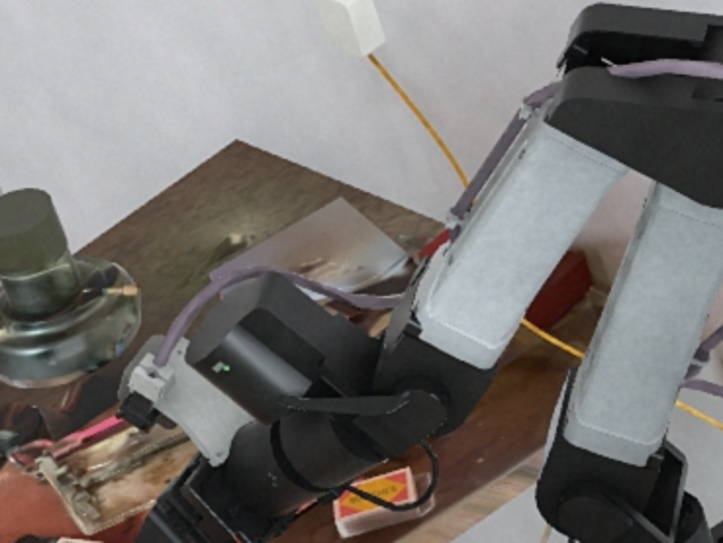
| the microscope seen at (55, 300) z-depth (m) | 2.94 |
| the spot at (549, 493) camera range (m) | 2.78 |
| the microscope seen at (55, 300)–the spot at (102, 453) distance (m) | 0.21 |
